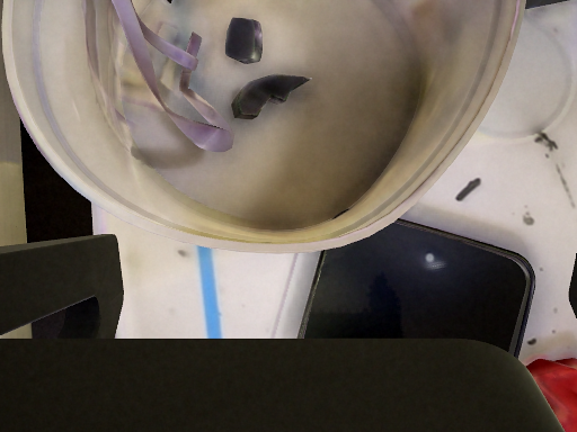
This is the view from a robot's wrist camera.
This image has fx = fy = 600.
depth of the purple ribbon
(in cm)
Answer: roughly 22.4 cm
How much distance lies between the purple ribbon seen at (216,142) and the small dark block seen at (245,41), point to point, in cm?
Answer: roughly 5.6 cm
the depth at the small dark block, in cm?
Answer: roughly 25.4 cm
distance camera the dark jagged fragment
(in cm)
Answer: roughly 24.6 cm
Measure the width of the small dark block from the image. (in cm)
Answer: roughly 1.6 cm
